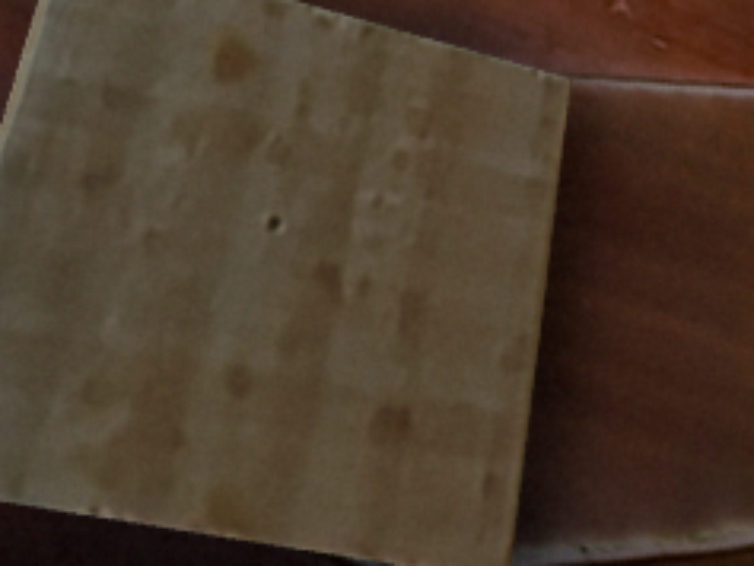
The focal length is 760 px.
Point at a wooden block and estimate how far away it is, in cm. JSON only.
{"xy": [237, 287], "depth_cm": 7.4}
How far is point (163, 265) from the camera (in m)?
0.073
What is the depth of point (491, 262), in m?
0.080
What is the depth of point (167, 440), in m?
0.069
